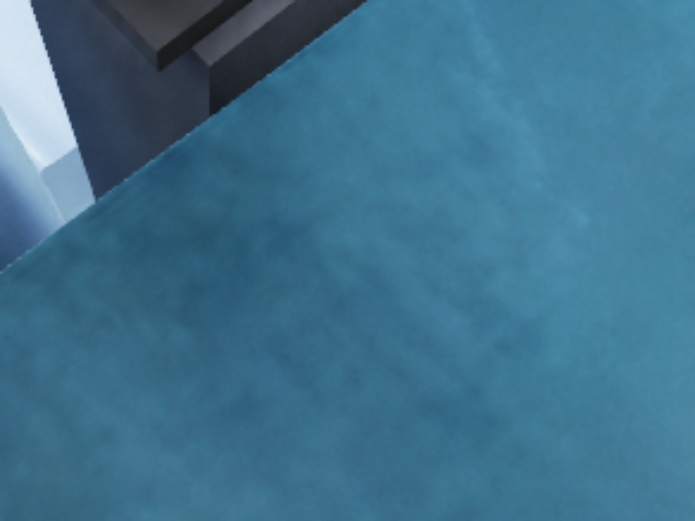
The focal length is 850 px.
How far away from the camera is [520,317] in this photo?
0.948 feet

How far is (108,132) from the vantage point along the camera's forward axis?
48.3 centimetres

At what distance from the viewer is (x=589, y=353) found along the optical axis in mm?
288

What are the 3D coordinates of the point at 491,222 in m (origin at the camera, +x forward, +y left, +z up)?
(0.299, -0.047, 0.012)

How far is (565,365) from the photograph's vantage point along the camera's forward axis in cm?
28.6

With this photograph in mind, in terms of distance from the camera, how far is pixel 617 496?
0.900 feet

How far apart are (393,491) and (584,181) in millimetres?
126

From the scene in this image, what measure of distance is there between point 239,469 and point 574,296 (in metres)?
0.125

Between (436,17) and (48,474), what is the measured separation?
0.685ft

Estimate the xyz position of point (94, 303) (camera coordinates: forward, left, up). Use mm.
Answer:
(268, 82, -14)

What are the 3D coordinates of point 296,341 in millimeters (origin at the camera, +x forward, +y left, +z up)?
(274, 17, -26)

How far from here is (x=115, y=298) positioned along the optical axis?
0.884 feet

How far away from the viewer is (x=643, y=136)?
31.8 cm

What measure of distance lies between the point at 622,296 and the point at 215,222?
137mm

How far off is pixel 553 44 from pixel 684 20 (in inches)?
1.95

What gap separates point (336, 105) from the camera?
0.999 ft

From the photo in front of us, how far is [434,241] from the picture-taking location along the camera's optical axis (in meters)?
0.293
